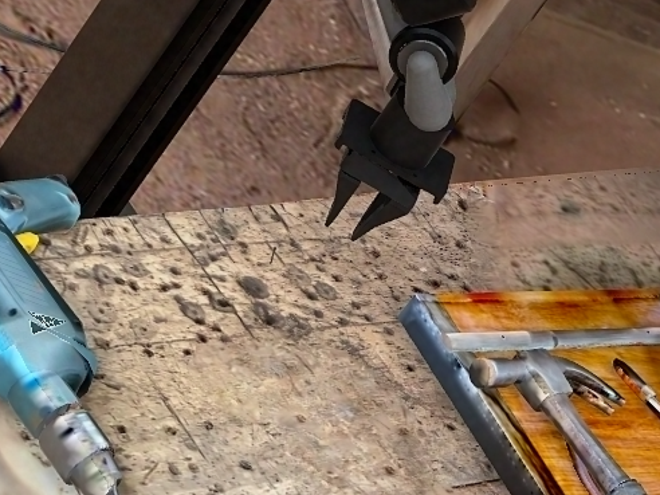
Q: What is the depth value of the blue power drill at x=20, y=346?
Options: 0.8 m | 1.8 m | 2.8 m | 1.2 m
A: 2.8 m
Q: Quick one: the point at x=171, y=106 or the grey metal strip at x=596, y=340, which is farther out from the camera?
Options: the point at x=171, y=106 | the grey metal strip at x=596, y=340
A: the point at x=171, y=106
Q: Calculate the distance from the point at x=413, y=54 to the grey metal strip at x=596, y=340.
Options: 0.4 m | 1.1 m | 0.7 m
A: 0.4 m
